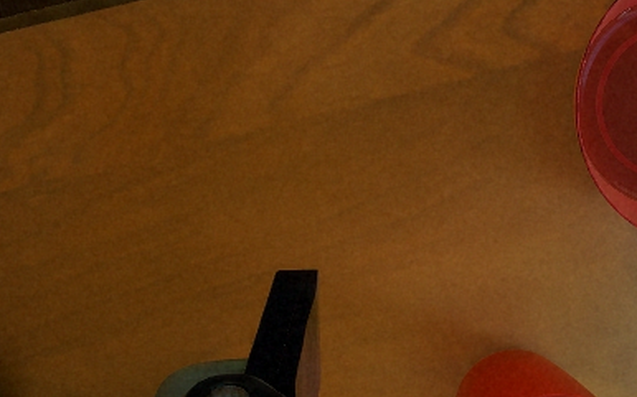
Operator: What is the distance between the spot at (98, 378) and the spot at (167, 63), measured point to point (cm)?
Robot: Approximately 14.8 centimeters
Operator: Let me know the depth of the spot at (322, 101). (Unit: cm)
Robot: Approximately 41.1 centimeters
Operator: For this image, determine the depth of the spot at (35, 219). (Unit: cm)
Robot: Approximately 42.1 centimeters
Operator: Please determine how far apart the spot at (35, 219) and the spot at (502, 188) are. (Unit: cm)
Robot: Approximately 21.0 centimeters
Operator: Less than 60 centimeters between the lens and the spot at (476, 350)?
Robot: Yes
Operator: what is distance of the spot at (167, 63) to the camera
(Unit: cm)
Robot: Approximately 41.0 centimeters
